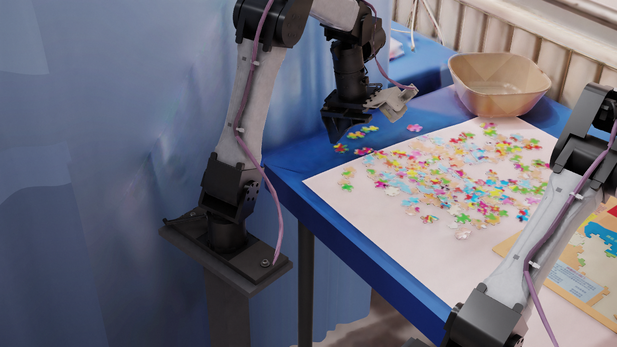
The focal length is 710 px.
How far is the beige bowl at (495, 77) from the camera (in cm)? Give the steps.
True size ≈ 20.4 cm
Opposite edges: (454, 85), (551, 85)
Size in pixels = 551 − 454 = 97 px
Depth = focal length × true size / size in pixels = 710 × 20.4 / 97 = 149.3 cm
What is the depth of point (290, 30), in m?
1.039
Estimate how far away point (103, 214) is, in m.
1.334
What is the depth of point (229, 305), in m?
1.213
